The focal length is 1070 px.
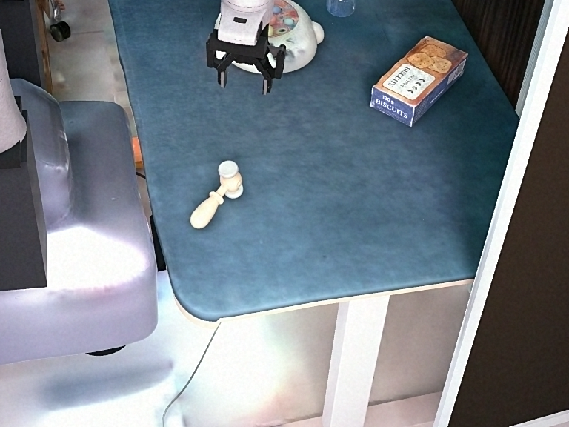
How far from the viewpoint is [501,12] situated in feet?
7.48

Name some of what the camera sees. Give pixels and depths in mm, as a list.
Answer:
- wooden mallet (206, 207): 1804 mm

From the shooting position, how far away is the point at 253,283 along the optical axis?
5.712ft

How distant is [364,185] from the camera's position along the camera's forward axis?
1910 millimetres

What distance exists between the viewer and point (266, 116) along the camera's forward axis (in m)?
2.02

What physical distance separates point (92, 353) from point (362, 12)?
38.39 inches

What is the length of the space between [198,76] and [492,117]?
1.882 ft

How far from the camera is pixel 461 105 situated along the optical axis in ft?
6.81

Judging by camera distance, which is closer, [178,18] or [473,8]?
[178,18]

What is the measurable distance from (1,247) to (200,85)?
494 millimetres

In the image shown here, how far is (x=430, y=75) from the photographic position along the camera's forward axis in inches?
80.80

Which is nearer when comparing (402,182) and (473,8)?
(402,182)

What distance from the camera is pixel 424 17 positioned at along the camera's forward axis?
2.26m

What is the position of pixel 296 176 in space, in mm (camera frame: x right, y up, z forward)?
(22, 67, 1917)

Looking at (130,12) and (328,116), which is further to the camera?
(130,12)

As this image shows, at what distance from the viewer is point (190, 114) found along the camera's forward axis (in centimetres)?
201.4

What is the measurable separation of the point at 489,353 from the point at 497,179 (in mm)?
314

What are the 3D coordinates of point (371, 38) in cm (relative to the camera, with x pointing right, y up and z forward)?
(17.9, 36.0, 220.4)
